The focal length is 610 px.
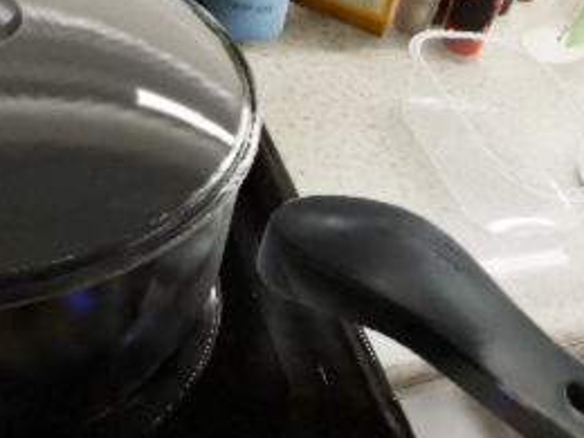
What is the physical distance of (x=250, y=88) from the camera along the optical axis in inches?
9.02

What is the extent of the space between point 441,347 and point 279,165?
0.21m

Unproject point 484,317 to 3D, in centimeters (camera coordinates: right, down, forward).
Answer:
(5.3, 2.8, 16.0)

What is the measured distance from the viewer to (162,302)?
19.7 cm

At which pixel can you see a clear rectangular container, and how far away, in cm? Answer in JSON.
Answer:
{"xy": [580, 147], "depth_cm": 47.6}

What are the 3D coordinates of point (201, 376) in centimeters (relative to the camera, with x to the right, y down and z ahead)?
(-3.8, 6.8, 25.6)

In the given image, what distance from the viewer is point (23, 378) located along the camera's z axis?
0.18 metres

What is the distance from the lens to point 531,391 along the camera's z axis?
14.8cm

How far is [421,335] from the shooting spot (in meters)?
0.15

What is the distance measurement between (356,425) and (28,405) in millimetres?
125

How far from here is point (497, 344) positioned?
15.5cm

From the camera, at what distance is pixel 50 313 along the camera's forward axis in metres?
0.16

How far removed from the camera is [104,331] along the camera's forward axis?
7.16 inches
